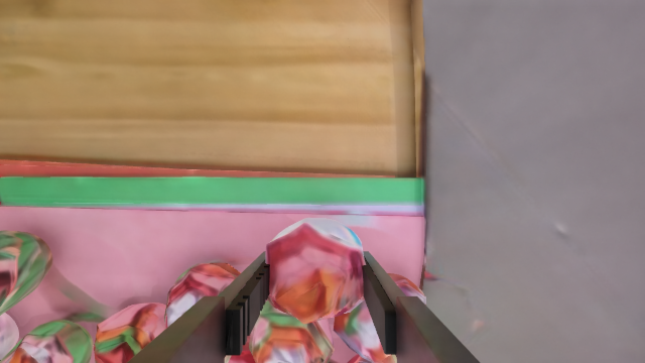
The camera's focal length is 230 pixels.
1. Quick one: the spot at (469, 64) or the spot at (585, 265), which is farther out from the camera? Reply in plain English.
Between the spot at (585, 265) and the spot at (469, 64), the object deeper in the scene is the spot at (585, 265).
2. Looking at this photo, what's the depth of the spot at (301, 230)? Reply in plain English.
Relative to the camera, the spot at (301, 230) sits at a depth of 95 millimeters.
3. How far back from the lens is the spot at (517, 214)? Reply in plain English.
The estimated depth of the spot at (517, 214) from the camera is 148 millimeters.
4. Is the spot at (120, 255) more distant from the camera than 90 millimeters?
yes
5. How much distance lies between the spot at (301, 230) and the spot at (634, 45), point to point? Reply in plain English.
The actual distance between the spot at (301, 230) and the spot at (634, 45) is close to 205 millimeters.
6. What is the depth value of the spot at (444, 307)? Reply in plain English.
The spot at (444, 307) appears at a camera distance of 162 millimeters.
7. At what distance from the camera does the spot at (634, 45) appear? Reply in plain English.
Along the camera's viewing axis, the spot at (634, 45) is 128 millimeters out.
